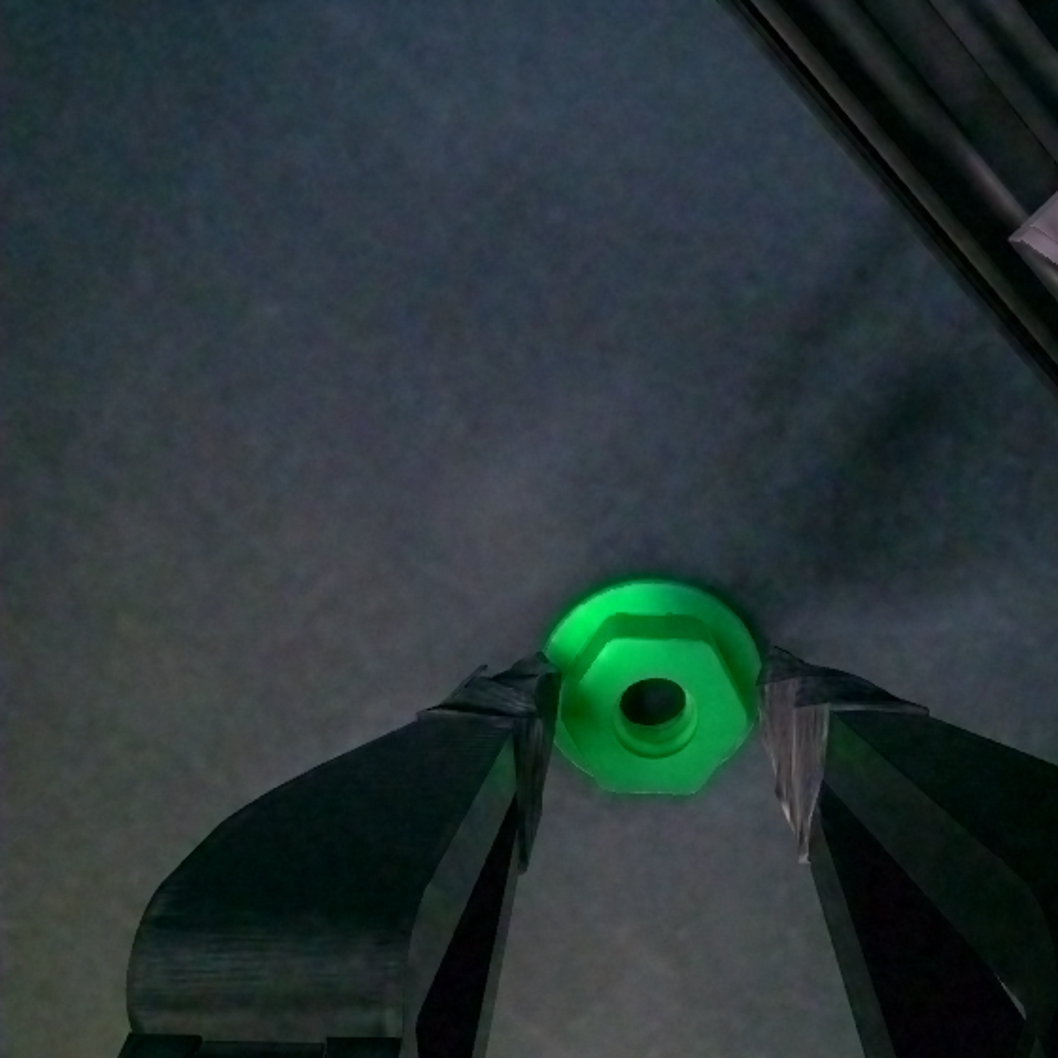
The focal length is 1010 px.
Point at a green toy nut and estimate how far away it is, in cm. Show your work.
Pixel: (679, 650)
Opposite edges: (651, 578), (651, 793)
Span in the image = 793 − 578 = 215 px
True span ≈ 3.1 cm
Depth = focal length × true span ÷ span in the image = 1010 × 3.1 ÷ 215 = 14.6 cm
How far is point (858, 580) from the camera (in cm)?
15.5
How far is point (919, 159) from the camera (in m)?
0.12
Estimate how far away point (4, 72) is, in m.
0.13
